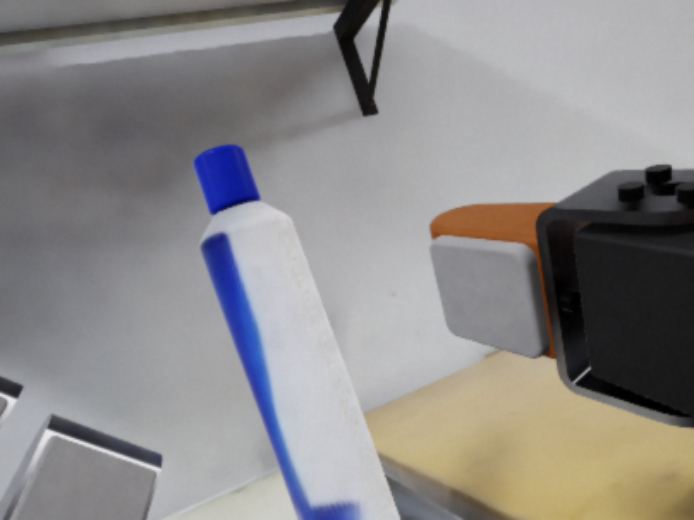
Query: Give me the depth of the spot at (677, 381). [centimetres] Tell me briefly.
Result: The spot at (677, 381) has a depth from the camera of 8.2 centimeters.
Query: What's the distance from my viewpoint to the spot at (591, 235)? [centimetres] Tell me briefly.
Result: From where the picture was taken, the spot at (591, 235) is about 8.6 centimeters away.
Query: Work out how far the spot at (334, 388) is from the camera's viewpoint. [centimetres] Tell me briefly.
Result: From the viewpoint of this photo, the spot at (334, 388) is 17.3 centimeters away.
Query: Checking: how far is the spot at (148, 503) from my camera right now? [centimetres] Tell me briefly.
Result: The distance from the camera to the spot at (148, 503) is 13.0 centimeters.
